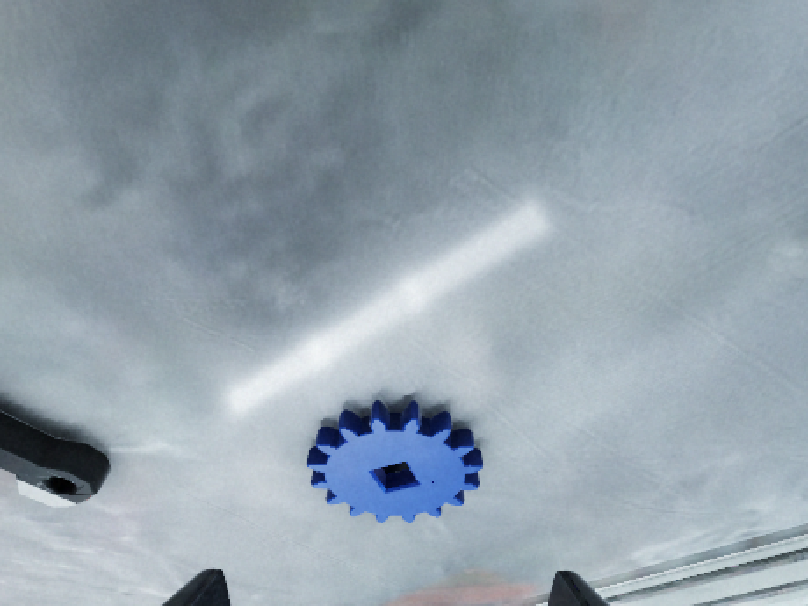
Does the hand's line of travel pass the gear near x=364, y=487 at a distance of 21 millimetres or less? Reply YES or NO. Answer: YES
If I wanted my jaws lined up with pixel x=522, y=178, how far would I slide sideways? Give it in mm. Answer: Right by 25 millimetres
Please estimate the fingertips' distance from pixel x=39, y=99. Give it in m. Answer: 0.113 metres
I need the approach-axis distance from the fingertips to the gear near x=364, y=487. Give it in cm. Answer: 4.1 centimetres
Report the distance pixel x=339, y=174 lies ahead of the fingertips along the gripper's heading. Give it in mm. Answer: 26 millimetres
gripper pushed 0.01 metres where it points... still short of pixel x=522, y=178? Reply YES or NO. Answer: YES
